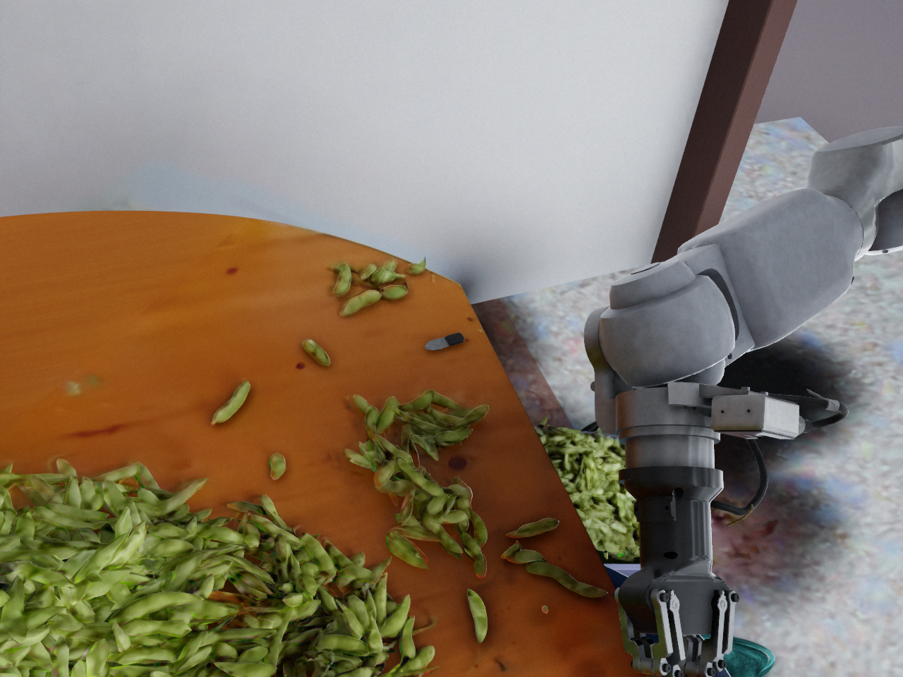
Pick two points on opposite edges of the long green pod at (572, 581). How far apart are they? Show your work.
Actual size ~ 6.5 cm
Edge pixels: (527, 562), (603, 595)
Size in the image = sqrt((603 - 527)**2 + (595 - 562)**2) = 83 px
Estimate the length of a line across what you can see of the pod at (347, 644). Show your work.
Actual size ~ 3.7 cm
Edge pixels: (317, 641), (368, 647)
Size in the image = sqrt((368 - 317)**2 + (647 - 641)**2) = 51 px
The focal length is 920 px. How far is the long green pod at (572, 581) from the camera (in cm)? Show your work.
Depth = focal length * actual size / size in the image = 920 * 6.5 / 83 = 72.0 cm
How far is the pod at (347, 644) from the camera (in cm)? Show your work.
Depth = focal length * actual size / size in the image = 920 * 3.7 / 51 = 66.7 cm
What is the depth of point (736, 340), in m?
0.69
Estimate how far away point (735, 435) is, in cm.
61.4
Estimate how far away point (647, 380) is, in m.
0.65
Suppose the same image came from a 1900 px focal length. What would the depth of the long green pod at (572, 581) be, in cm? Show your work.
Depth = focal length * actual size / size in the image = 1900 * 6.5 / 83 = 148.8 cm
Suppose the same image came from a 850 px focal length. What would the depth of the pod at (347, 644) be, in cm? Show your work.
Depth = focal length * actual size / size in the image = 850 * 3.7 / 51 = 61.7 cm
